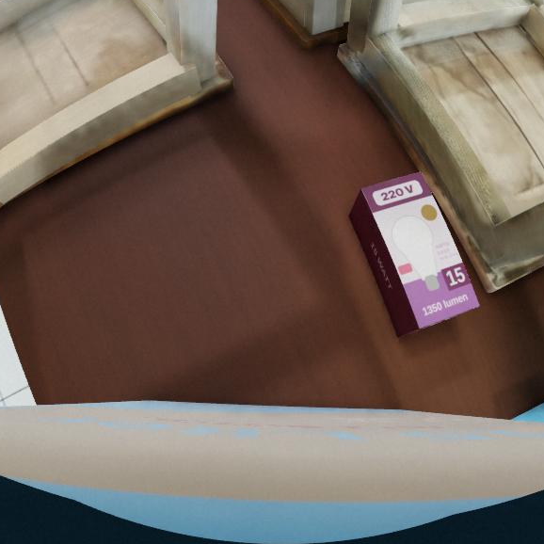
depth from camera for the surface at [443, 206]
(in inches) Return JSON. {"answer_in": 18.8}
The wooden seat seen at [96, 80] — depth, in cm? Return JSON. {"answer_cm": 50.1}
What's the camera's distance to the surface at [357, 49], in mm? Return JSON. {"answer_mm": 501}
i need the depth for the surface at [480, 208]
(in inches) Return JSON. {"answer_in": 16.7}
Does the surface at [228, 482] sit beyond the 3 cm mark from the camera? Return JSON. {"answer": true}
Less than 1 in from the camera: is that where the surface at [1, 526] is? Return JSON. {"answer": true}
